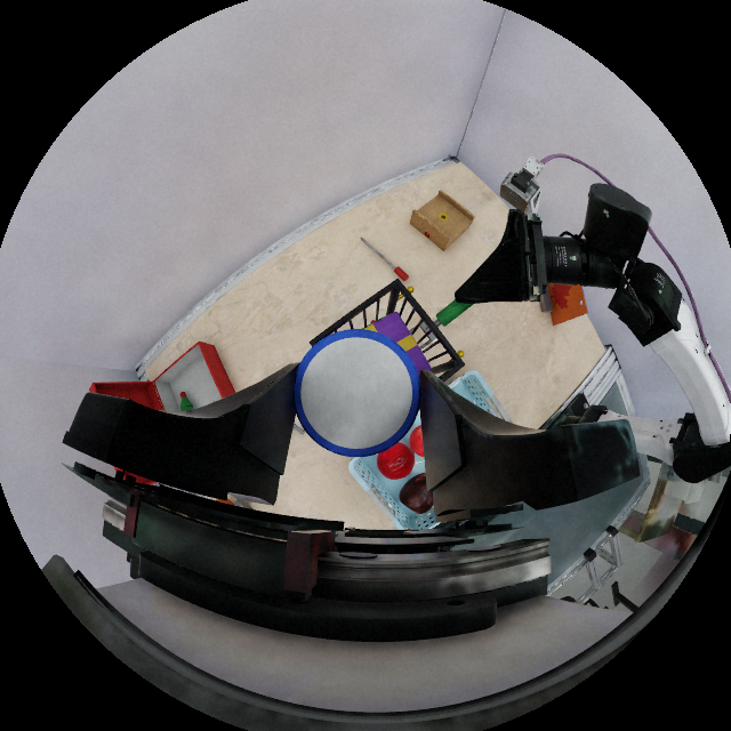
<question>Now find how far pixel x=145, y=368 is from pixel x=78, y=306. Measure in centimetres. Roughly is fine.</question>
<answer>32</answer>
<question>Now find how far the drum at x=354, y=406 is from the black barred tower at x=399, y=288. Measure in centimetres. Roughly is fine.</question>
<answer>13</answer>
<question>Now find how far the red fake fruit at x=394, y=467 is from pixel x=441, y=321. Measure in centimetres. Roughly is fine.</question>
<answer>28</answer>
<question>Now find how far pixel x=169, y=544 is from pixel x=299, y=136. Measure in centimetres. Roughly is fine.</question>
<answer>55</answer>
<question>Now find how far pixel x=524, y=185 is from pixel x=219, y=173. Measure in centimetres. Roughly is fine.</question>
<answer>46</answer>
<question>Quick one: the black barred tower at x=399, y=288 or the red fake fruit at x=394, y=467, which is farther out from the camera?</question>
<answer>red fake fruit</answer>
